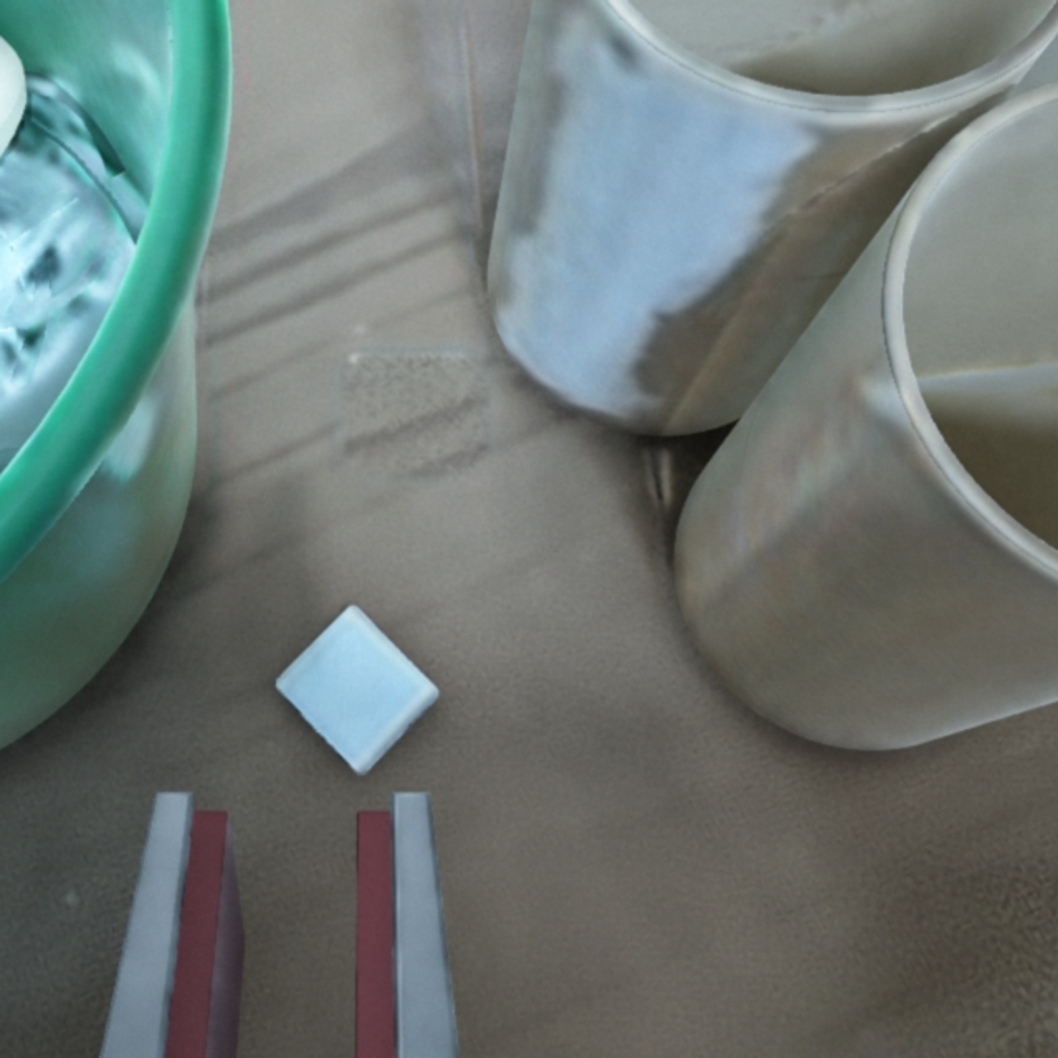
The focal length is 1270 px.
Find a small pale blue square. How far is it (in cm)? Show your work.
Pixel: (333, 693)
Edge pixels: (311, 644), (401, 735)
Size in pixels = √((401 − 311)² + (735 − 644)²) = 128 px
Real size ≈ 2.1 cm
Distance = focal length × real size ÷ size in pixels = 1270 × 2.1 ÷ 128 = 20.8 cm
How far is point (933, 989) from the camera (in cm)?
20.1
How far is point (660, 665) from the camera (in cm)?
21.6
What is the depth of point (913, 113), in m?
0.137
